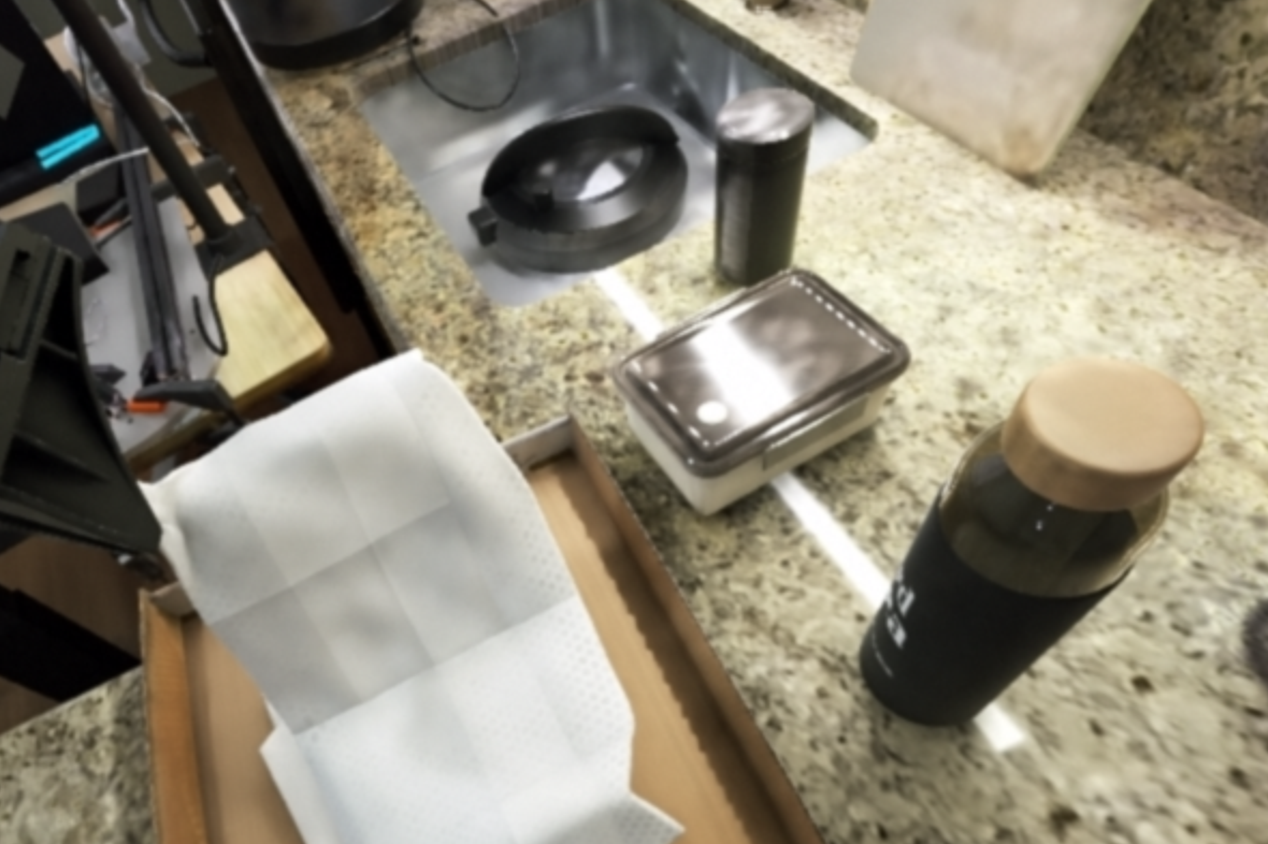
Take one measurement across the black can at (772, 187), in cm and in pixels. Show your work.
Actual size ≈ 6.3 cm
Edge pixels: (716, 186), (803, 189)
Size in pixels = √((803 - 716)² + (189 - 186)²) = 87 px
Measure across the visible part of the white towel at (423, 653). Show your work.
Actual size ≈ 18.2 cm
Edge pixels: (292, 735), (567, 565)
Size in pixels = √((567 - 292)² + (735 - 565)²) = 323 px
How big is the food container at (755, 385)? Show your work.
Actual size ≈ 16.9 cm
Edge pixels: (644, 446), (872, 317)
Size in pixels = √((872 - 644)² + (446 - 317)²) = 262 px
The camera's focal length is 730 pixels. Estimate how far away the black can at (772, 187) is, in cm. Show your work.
Distance from the camera = focal length × actual size / size in pixels = 730 × 6.3 / 87 = 52.9 cm
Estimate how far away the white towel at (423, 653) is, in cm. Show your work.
Distance from the camera = focal length × actual size / size in pixels = 730 × 18.2 / 323 = 41.1 cm
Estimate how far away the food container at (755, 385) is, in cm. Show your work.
Distance from the camera = focal length × actual size / size in pixels = 730 × 16.9 / 262 = 47.1 cm
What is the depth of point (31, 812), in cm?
47.6
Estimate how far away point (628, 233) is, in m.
0.836
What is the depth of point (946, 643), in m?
0.321
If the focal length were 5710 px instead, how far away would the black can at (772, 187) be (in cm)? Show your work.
Distance from the camera = focal length × actual size / size in pixels = 5710 × 6.3 / 87 = 413.5 cm
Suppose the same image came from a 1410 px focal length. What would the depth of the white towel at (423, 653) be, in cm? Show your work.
Distance from the camera = focal length × actual size / size in pixels = 1410 × 18.2 / 323 = 79.4 cm
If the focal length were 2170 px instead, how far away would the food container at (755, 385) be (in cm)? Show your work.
Distance from the camera = focal length × actual size / size in pixels = 2170 × 16.9 / 262 = 140.0 cm
